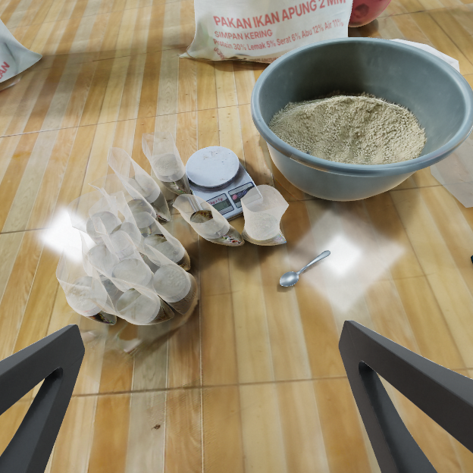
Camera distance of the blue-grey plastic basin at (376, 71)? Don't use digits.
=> Six hundred eighty-five millimetres.
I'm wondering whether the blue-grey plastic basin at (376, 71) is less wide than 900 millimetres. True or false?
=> True.
